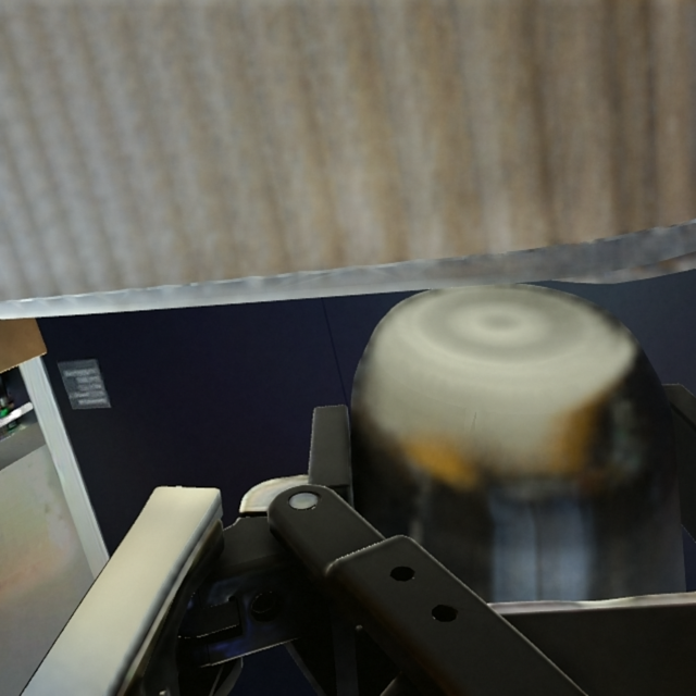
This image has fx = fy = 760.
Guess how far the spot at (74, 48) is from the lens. 2.9 inches
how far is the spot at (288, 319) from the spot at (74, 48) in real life 81.6 inches
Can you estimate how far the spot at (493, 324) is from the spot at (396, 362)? 0.9 inches
